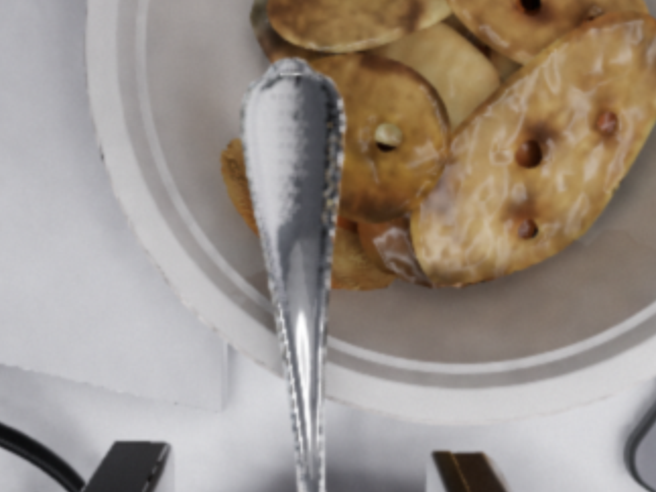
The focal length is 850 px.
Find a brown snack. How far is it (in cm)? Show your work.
Location: (583, 167)
Edge pixels: (489, 95), (602, 209)
Apparent size = sqrt((602 - 489)^2 + (209 - 95)^2) = 161 px
Real size ≈ 4.0 cm
Distance = focal length * real size / apparent size = 850 * 4.0 / 161 = 21.1 cm
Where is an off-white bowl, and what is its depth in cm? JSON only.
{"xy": [462, 356], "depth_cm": 17.8}
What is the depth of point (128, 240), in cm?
22.4
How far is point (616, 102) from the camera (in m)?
0.201
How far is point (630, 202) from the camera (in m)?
0.206
